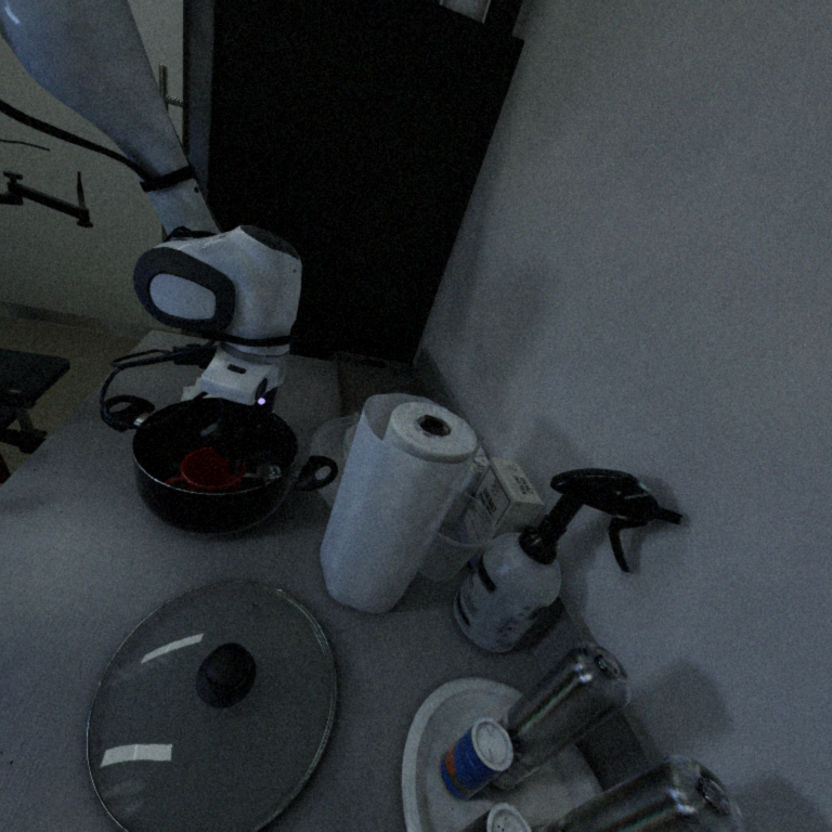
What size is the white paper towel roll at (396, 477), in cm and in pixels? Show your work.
Physical size: about 30.5 cm
Endpoints: (335, 600), (434, 402)
Size in pixels = sqrt((434 - 335)^2 + (600 - 402)^2) = 221 px
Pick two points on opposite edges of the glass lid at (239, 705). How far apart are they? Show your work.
Physical size: about 24.4 cm
Endpoints: (91, 705), (335, 705)
Size in pixels = 335 - 91 = 244 px
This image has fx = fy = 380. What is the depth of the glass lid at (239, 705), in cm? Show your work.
Depth = focal length * physical size / size in pixels = 380 * 24.4 / 244 = 38.0 cm
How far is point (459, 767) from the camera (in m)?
0.377
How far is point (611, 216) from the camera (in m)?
0.552
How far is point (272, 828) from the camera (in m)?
0.347
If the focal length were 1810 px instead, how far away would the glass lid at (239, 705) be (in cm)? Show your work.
Depth = focal length * physical size / size in pixels = 1810 * 24.4 / 244 = 181.0 cm
